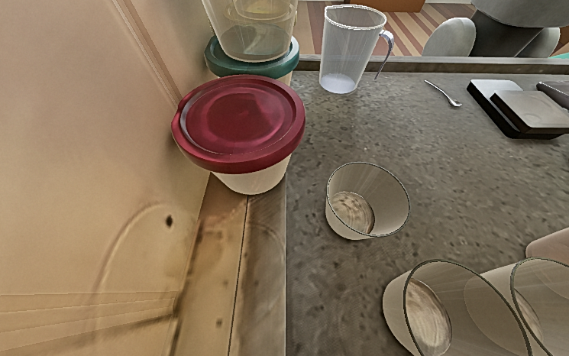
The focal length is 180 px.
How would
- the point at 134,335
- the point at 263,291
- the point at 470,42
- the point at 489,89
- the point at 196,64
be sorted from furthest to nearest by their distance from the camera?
the point at 470,42
the point at 489,89
the point at 196,64
the point at 263,291
the point at 134,335

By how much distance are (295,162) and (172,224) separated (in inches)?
6.90

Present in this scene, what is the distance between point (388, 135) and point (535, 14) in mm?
464

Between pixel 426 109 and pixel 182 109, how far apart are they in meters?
0.38

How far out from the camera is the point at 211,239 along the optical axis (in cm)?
12.9

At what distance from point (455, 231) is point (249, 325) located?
23.9 cm

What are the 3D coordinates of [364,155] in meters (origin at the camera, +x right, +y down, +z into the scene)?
(0.117, -0.033, 0.261)

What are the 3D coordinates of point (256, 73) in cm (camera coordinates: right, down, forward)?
(-2.1, -7.7, 13.4)

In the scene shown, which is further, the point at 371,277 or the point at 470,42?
the point at 470,42

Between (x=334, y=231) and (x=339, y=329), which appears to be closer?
(x=339, y=329)

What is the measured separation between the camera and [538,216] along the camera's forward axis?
0.698 feet

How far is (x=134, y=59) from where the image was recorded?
7.9cm

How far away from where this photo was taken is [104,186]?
0.219 feet

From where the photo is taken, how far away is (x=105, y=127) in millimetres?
67

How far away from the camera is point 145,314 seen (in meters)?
0.09

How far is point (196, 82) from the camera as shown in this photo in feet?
0.44

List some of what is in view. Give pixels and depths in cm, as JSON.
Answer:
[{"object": "clear cup", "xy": [371, 207], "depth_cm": 21.5}, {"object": "small scale", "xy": [533, 106], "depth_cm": 27.6}, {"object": "translucent measuring jug", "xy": [361, 37], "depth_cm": 25.1}]

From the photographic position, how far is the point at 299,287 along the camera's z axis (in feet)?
0.58
